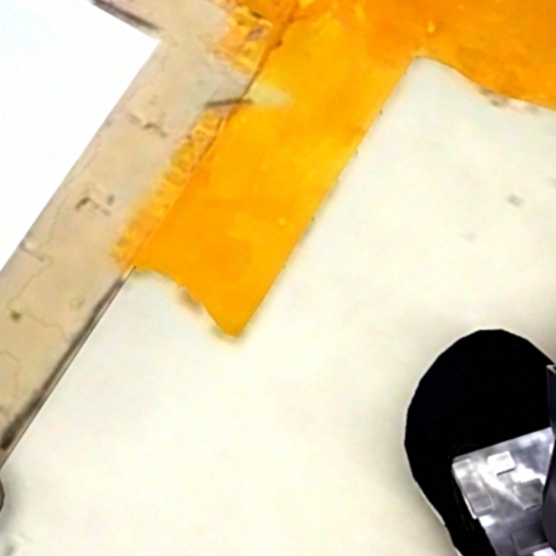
(1) How far apart are the spot at <158, 241> and the spot at <484, 431> in real space, point to point? Reply in plain English.
Solution: distance from the spot at <158, 241> to the spot at <484, 431> is roughly 149 millimeters
(2) What depth would a depth sensor at the camera report for the spot at <27, 3>? Reply in plain English.
Solution: The distance between the lens and the spot at <27, 3> is 782 millimeters.
(3) The spot at <108, 235> — depth? Reply in plain English.
Solution: In this image, the depth of the spot at <108, 235> is roughly 738 millimeters.
(4) Checking: how far is the spot at <158, 241> from my camera right now? Reply in plain English.
Solution: Measured from the camera, the spot at <158, 241> is 735 millimeters away.
(5) Check whether the distance from the camera to the spot at <514, 450> exceeds 2000 millimeters.
Solution: no
(6) Quick one: depth of the spot at <144, 256>? Reply in plain English.
Solution: The spot at <144, 256> lies at roughly 733 millimeters from the camera.
